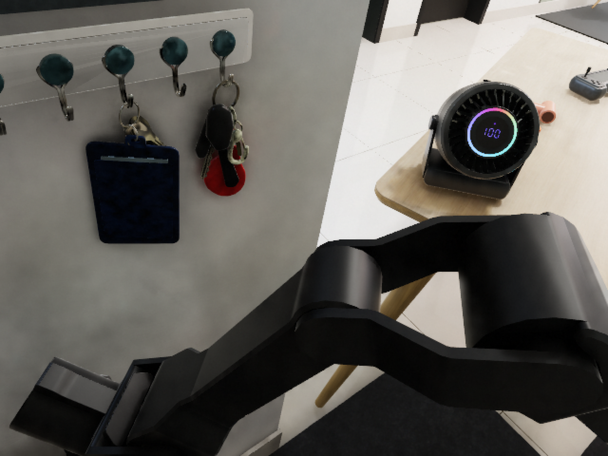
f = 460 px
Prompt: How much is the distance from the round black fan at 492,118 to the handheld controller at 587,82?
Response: 641 millimetres

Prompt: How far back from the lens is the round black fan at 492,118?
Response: 714 millimetres

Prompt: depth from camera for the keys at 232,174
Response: 467 millimetres

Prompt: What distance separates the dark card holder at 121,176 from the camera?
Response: 391 millimetres

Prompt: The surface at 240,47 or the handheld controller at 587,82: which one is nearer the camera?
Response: the surface at 240,47

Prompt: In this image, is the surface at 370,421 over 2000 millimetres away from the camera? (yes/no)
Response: no

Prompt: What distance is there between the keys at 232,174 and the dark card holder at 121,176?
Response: 112 millimetres

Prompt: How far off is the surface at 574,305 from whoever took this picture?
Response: 168 millimetres

